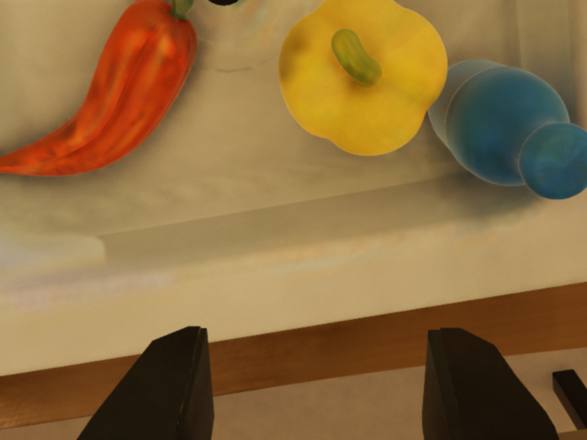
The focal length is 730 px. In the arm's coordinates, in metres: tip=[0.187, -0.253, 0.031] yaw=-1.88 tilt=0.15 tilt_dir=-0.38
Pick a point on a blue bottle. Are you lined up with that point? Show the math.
Blue bottle: at (549, 150)
Going straight down, the gripper lands at: (316, 241)
Gap right in the picture ≈ 0.052 m
Gap up in the picture ≈ 0.038 m
Picture right, in the arm's axes = (cos(yaw), sin(yaw)) = (cos(-1.88), sin(-1.88)) = (-0.304, -0.953)
Picture up, in the arm's axes = (-sin(yaw), cos(yaw)) = (0.953, -0.304)
Move = gap right · picture right + gap up · picture up = 0.052 · (-0.304, -0.953) + 0.038 · (0.953, -0.304) = (0.020, -0.061) m
Target = tip + move = (0.187, -0.253) + (0.020, -0.061) = (0.207, -0.314) m
Distance to move = √(0.020² + (-0.061)²) = 0.064 m
Lined up (within 0.02 m)? 0.064 ≥ 0.02, so no
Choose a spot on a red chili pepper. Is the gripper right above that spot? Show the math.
Red chili pepper: at (142, 78)
Going straight down, the gripper lands at: (316, 241)
Gap right in the picture ≈ -0.055 m
Gap up in the picture ≈ 0.045 m
Picture right, in the arm's axes = (cos(yaw), sin(yaw)) = (cos(-1.88), sin(-1.88)) = (-0.304, -0.953)
Picture up, in the arm's axes = (-sin(yaw), cos(yaw)) = (0.953, -0.304)
Move = gap right · picture right + gap up · picture up = -0.055 · (-0.304, -0.953) + 0.045 · (0.953, -0.304) = (0.060, 0.039) m
Target = tip + move = (0.187, -0.253) + (0.060, 0.039) = (0.247, -0.214) m
Distance to move = √(0.060² + 0.039²) = 0.072 m
Lined up (within 0.02 m)? 0.072 ≥ 0.02, so no
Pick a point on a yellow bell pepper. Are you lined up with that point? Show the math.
Yellow bell pepper: at (366, 58)
Going straight down, the gripper lands at: (316, 241)
Gap right in the picture ≈ 0.013 m
Gap up in the picture ≈ 0.056 m
Picture right, in the arm's axes = (cos(yaw), sin(yaw)) = (cos(-1.88), sin(-1.88)) = (-0.304, -0.953)
Picture up, in the arm's axes = (-sin(yaw), cos(yaw)) = (0.953, -0.304)
Move = gap right · picture right + gap up · picture up = 0.013 · (-0.304, -0.953) + 0.056 · (0.953, -0.304) = (0.049, -0.029) m
Target = tip + move = (0.187, -0.253) + (0.049, -0.029) = (0.236, -0.282) m
Distance to move = √(0.049² + (-0.029)²) = 0.057 m
Lined up (within 0.02 m)? 0.057 ≥ 0.02, so no
